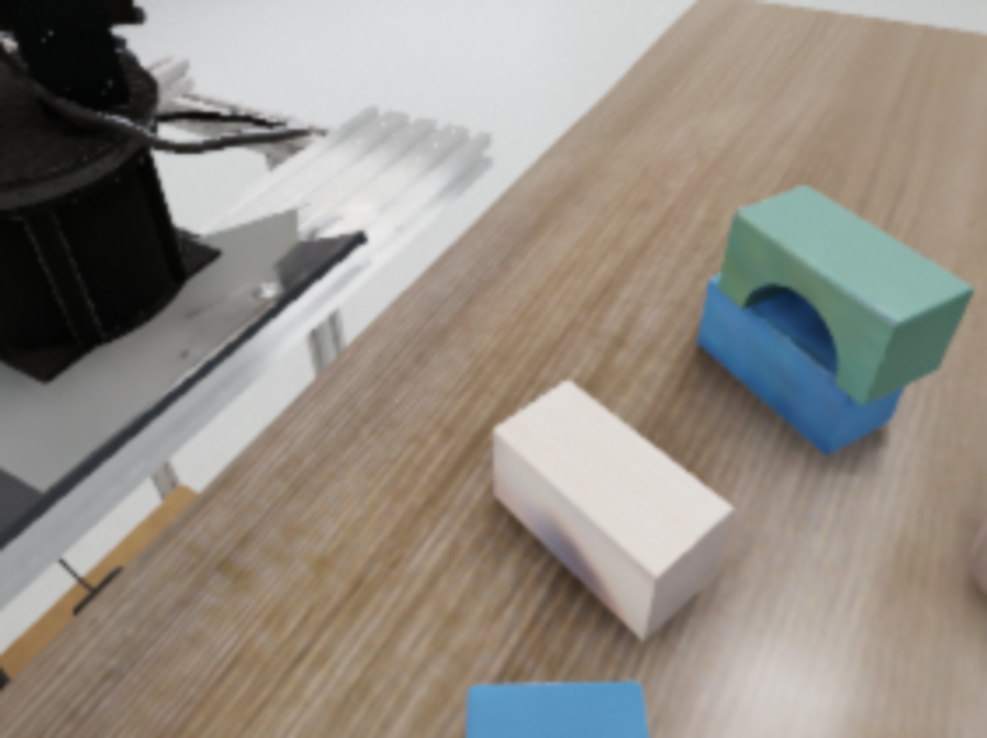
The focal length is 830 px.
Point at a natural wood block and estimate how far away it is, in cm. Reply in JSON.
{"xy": [645, 550], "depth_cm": 19.4}
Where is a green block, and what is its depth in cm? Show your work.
Pixel: (876, 278)
Endpoints: (731, 230), (941, 360)
Span in pixels = sqrt((941 - 731)^2 + (360 - 230)^2) = 247 px
Actual span ≈ 6.8 cm
Depth = focal length * actual span / span in pixels = 830 * 6.8 / 247 = 22.9 cm
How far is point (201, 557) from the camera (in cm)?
23.2
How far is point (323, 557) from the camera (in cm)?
23.1
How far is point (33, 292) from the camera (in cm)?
27.9
